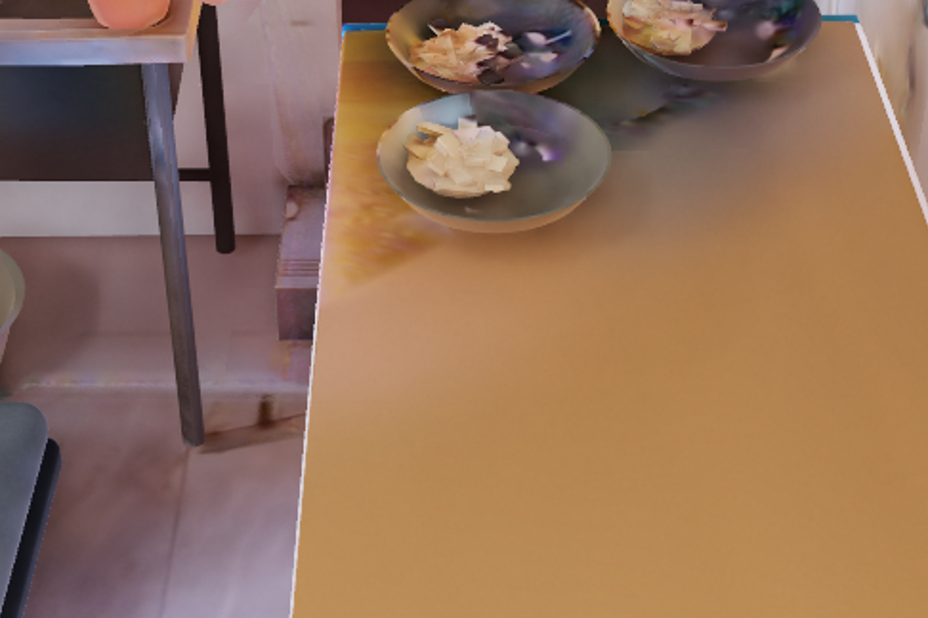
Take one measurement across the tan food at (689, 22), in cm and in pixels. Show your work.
True size ≈ 12.6 cm
Opposite edges: (622, 22), (727, 22)
Size in pixels = 727 − 622 = 105 px
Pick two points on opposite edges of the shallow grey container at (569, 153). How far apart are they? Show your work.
True size ≈ 25.0 cm
Opposite edges: (376, 161), (611, 161)
Size in pixels = 611 − 376 = 235 px
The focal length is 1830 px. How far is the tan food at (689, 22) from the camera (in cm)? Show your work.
Depth = focal length × true size ÷ size in pixels = 1830 × 12.6 ÷ 105 = 219.6 cm
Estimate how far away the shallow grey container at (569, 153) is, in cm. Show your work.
Depth = focal length × true size ÷ size in pixels = 1830 × 25.0 ÷ 235 = 194.7 cm
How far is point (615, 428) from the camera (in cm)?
166.6
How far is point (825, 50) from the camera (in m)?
2.19
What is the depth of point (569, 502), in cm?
159.2
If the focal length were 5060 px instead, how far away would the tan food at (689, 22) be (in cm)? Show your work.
Depth = focal length × true size ÷ size in pixels = 5060 × 12.6 ÷ 105 = 607.2 cm
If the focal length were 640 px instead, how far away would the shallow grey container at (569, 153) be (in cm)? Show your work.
Depth = focal length × true size ÷ size in pixels = 640 × 25.0 ÷ 235 = 68.1 cm
